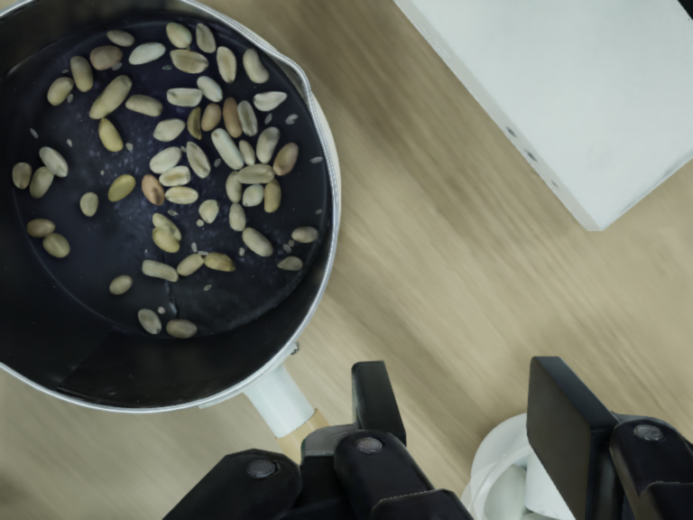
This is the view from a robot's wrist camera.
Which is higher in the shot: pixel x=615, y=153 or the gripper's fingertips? In the shot, pixel x=615, y=153 appears higher than the gripper's fingertips.
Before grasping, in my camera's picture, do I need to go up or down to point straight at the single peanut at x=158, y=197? Up in the wrist-cam view.
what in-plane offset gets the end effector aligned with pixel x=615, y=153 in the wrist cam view Shift 9 cm to the right and 4 cm up.
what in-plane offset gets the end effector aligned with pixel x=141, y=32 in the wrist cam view Needs 11 cm to the left and 9 cm up to point at pixel x=141, y=32.
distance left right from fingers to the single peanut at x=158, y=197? From here, 10 cm to the left.
